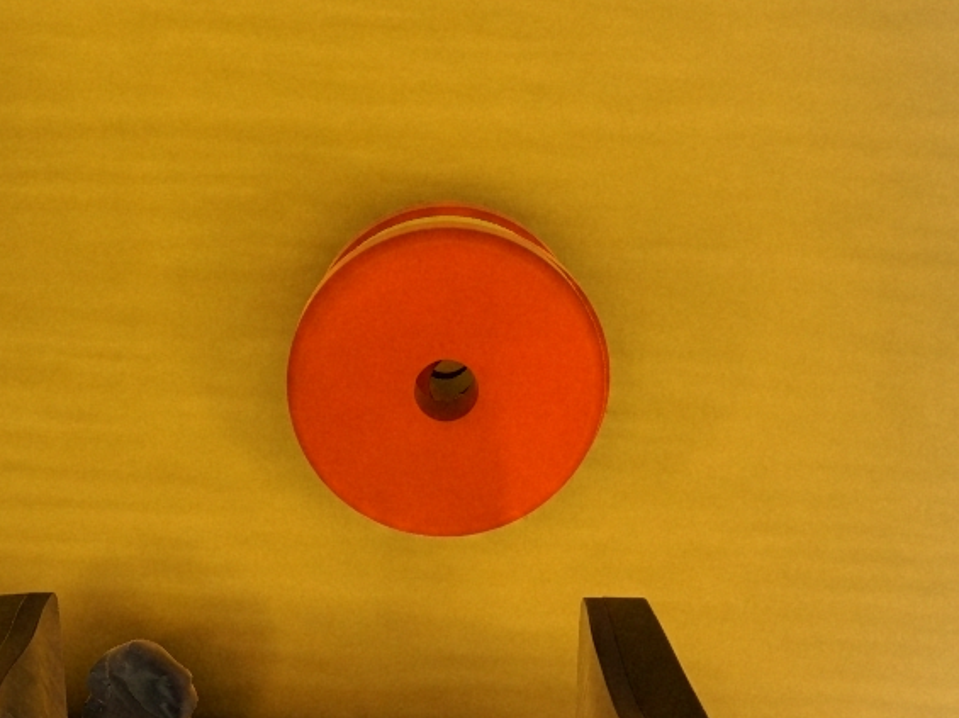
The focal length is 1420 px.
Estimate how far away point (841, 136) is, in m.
0.196
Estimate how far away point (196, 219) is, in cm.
20.0
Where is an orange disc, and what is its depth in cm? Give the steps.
Location: (374, 330)
Opposite edges: (302, 451), (587, 308)
Size in the image = sqrt((587 - 302)**2 + (451 - 308)**2) = 319 px
Physical size ~ 3.8 cm
Distance = focal length * physical size / size in the image = 1420 * 3.8 / 319 = 16.9 cm
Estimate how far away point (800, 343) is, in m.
0.205
